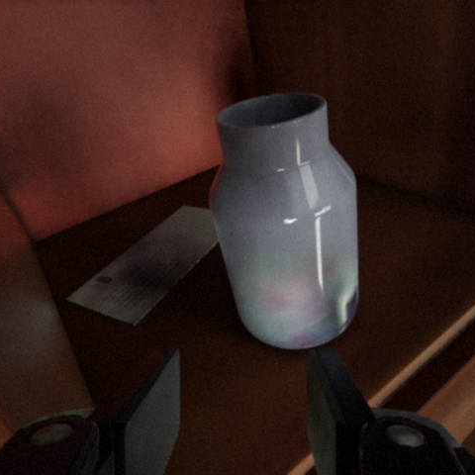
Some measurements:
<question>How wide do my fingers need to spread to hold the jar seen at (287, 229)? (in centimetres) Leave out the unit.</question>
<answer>8.1</answer>
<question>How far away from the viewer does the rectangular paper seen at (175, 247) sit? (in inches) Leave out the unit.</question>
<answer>14.6</answer>
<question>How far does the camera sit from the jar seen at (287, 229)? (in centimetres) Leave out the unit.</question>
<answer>19.2</answer>
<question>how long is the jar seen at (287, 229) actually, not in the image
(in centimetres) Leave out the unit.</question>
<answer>15.8</answer>
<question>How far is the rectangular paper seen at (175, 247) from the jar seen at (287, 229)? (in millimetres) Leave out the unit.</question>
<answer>203</answer>
